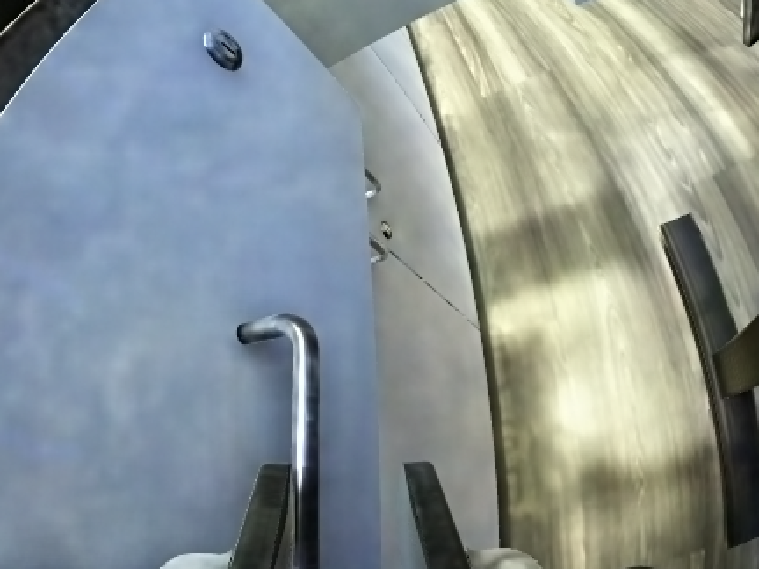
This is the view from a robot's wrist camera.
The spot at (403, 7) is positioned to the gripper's right.
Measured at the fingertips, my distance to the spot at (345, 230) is five inches.
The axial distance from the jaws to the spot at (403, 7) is seven inches.
